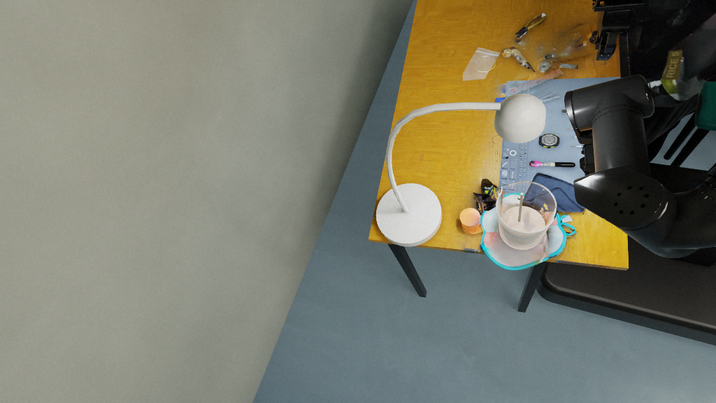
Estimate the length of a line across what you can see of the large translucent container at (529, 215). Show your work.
Actual size ≈ 11.5 cm
Edges: (497, 215), (555, 215)
Apparent size = 555 − 497 = 58 px
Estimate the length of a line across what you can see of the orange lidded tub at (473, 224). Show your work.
Actual size ≈ 6.9 cm
Edges: (469, 207), (471, 235)
Apparent size = √((471 − 469)² + (235 − 207)²) = 28 px
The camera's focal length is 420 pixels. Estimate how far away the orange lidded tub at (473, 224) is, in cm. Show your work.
Distance from the camera = focal length × actual size / apparent size = 420 × 6.9 / 28 = 103.5 cm
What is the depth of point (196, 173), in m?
1.24
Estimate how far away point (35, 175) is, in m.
0.84
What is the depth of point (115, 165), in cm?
100.0
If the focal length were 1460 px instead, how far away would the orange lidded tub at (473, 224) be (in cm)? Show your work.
Distance from the camera = focal length × actual size / apparent size = 1460 × 6.9 / 28 = 359.8 cm
